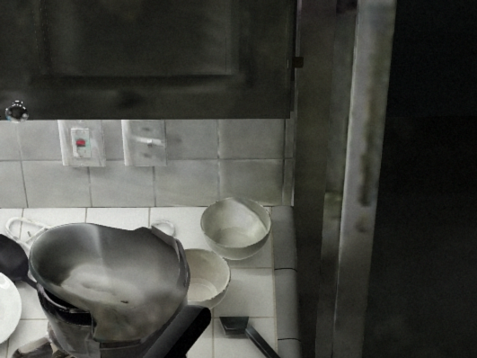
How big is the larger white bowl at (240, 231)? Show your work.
Actual span ≈ 11.9 cm
Edge pixels: (201, 228), (271, 228)
Apparent span = 271 - 201 = 70 px
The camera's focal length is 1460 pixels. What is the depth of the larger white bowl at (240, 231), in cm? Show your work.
Distance from the camera = focal length * actual span / apparent span = 1460 * 11.9 / 70 = 248.2 cm
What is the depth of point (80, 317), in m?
2.032
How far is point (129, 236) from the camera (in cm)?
207.8
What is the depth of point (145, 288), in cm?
198.6
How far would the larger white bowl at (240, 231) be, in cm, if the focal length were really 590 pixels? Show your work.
Distance from the camera = focal length * actual span / apparent span = 590 * 11.9 / 70 = 100.3 cm
